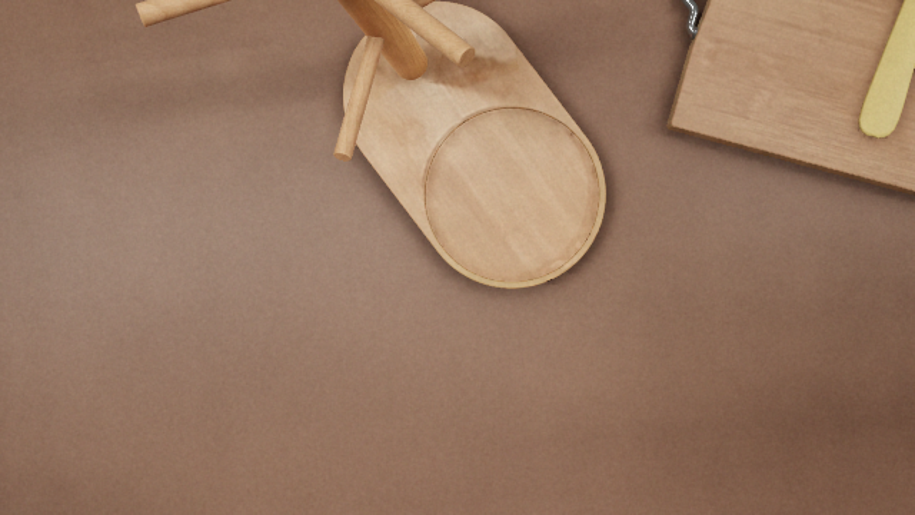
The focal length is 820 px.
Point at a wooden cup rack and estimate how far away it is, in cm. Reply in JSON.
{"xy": [441, 152], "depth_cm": 57.3}
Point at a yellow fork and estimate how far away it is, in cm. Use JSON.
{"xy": [877, 123], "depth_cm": 54.3}
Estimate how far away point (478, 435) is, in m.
0.589
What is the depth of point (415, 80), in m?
0.569
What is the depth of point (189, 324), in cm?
60.2
